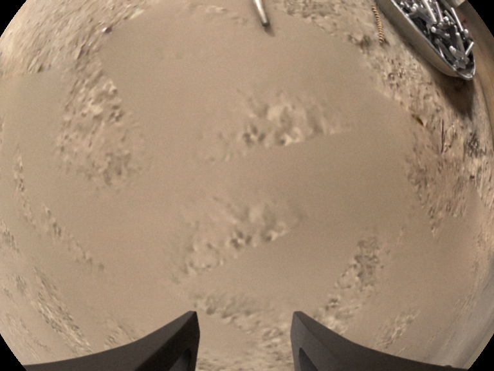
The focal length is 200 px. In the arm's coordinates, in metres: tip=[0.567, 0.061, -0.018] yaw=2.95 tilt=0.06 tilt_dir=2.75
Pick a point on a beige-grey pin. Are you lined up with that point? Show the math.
Beige-grey pin: at (263, 21)
Where the gripper would land: (239, 248)
Offset right in the picture ~ 0.019 m
Offset up in the picture ~ 0.183 m
Picture right, in the arm's axes = (cos(yaw), sin(yaw)) = (cos(2.95), sin(2.95)) = (-0.982, 0.190)
Picture up, in the arm's axes = (-sin(yaw), cos(yaw)) = (-0.190, -0.982)
Move = offset right * picture right + offset up * picture up = 0.019 * (-0.982, 0.190) + 0.183 * (-0.190, -0.982) = (-0.053, -0.176) m
New position = tip + move = (0.567, 0.061) + (-0.053, -0.176) = (0.514, -0.115) m
Length of the move = sqrt((-0.053)**2 + (-0.176)**2) = 0.184 m
Lined up (within 0.02 m)? 0.184 >= 0.02, so no
